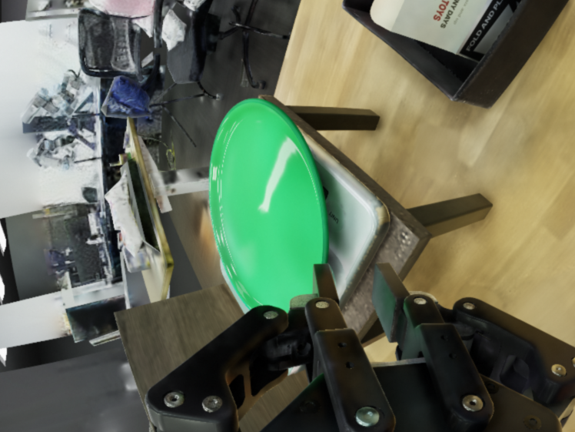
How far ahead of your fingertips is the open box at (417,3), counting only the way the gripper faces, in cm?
4.5 cm ahead.

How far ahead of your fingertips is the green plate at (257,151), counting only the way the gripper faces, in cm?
11.2 cm ahead.

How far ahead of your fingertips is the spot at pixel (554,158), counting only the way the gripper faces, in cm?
7.9 cm ahead.

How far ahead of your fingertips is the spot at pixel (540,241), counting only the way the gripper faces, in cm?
8.0 cm ahead.

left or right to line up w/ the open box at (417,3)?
Should be right.

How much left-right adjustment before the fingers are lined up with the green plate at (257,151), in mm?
From here, 54 mm left.

